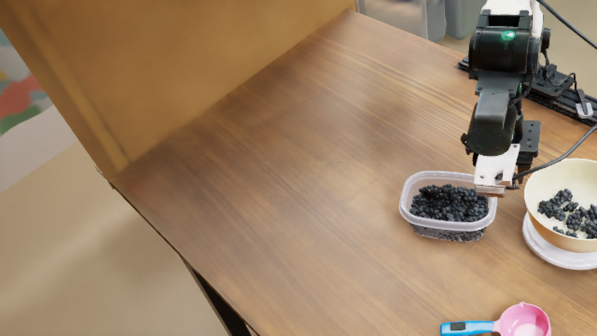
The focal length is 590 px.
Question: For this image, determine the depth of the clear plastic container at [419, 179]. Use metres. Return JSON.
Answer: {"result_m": 1.08}

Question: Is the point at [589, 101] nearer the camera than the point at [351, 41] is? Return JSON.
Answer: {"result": true}

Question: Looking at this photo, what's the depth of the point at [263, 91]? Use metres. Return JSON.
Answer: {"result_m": 1.46}

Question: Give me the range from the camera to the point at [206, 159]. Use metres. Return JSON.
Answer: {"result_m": 1.34}

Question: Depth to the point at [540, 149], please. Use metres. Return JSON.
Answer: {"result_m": 1.16}

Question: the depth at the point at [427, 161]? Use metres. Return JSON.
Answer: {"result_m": 1.20}

